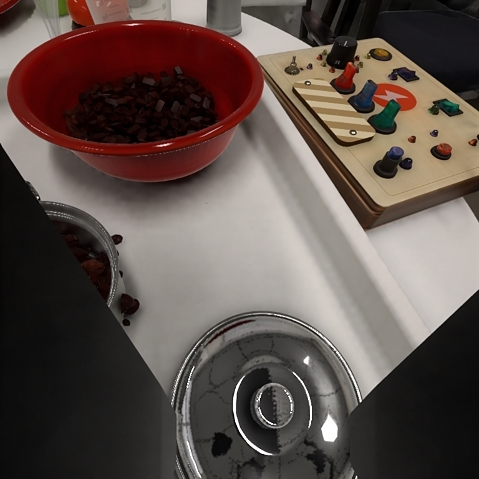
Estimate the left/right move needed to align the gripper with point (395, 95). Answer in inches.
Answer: right 5.1 inches
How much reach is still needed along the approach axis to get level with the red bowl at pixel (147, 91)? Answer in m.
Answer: 0.179 meters
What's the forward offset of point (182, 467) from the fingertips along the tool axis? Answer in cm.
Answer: 5.7 centimeters
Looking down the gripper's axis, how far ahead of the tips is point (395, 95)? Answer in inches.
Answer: 6.8 inches
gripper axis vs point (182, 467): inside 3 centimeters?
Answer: no
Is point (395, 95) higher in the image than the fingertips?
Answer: yes
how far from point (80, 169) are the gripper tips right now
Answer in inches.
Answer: 8.6 inches
